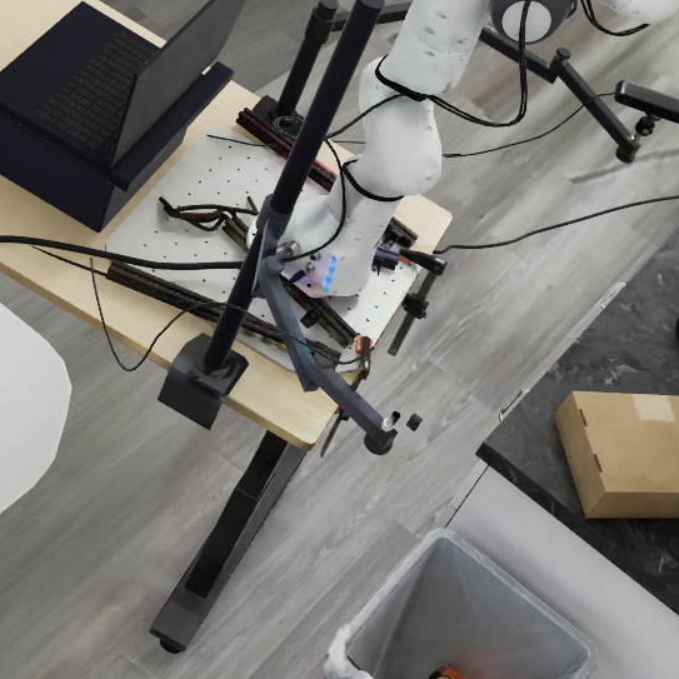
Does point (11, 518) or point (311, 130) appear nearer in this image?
point (311, 130)

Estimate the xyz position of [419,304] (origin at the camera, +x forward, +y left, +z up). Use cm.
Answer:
(267.1, -15.0, 6.5)

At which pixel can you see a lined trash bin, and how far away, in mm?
(498, 649), 2559 mm

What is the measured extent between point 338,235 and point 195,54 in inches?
14.91

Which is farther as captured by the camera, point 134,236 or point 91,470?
point 91,470

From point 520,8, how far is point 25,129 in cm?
84.4

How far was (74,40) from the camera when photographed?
2.468m

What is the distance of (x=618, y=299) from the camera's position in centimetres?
278.8

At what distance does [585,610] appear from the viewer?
253.9 centimetres

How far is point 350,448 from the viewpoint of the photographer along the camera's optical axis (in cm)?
346.5

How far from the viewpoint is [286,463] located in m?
3.262

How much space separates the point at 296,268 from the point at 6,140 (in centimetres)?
51.2

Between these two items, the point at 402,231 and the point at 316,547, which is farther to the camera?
the point at 316,547

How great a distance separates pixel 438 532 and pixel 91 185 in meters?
0.827

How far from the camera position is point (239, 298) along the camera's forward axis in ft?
7.167

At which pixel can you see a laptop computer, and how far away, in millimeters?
(61,83), 2394 millimeters

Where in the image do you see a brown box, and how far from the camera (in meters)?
(630, 467), 2.400 meters

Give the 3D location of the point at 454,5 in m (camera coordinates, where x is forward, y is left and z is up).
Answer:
(2.044, -0.163, 0.469)

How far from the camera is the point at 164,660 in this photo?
2948 millimetres

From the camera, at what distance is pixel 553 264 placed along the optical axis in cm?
413.7
